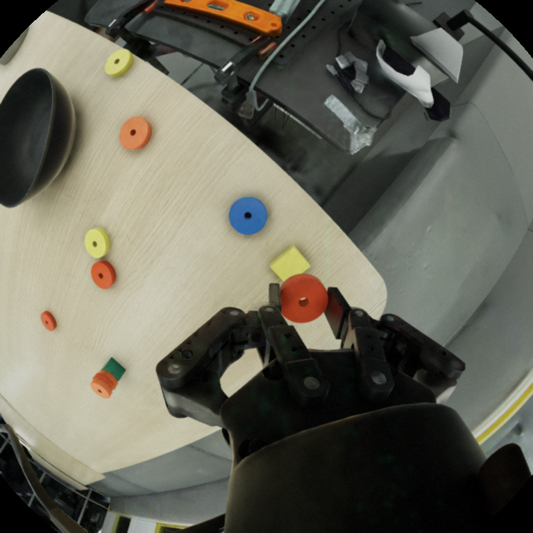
Operator: how far left-right is the blue disc at (243, 205) relative to the hand
Answer in m.
Robot: 0.048 meters left to line up with the blue disc at (243, 205).
Operator: In the wrist camera image, what side-to-side and up-down translation aligns the tool tip with the orange ring at (129, 139)? Answer in m.
Robot: Translate 0.168 meters left and 0.139 meters up.
Operator: wrist view, fingers at the blue disc at (243, 205), up or down?
Robot: Up, toward the blue disc at (243, 205).
Operator: Along the gripper's pointing direction, how far is the fingertip plane from the orange ring at (129, 139)? Answer in m.
Robot: I'd say 0.067 meters.
Operator: Along the line the hand is pointing, how far ahead of the fingertips does the blue disc at (243, 205) lie? Answer in m.
Robot: About 0.069 meters.
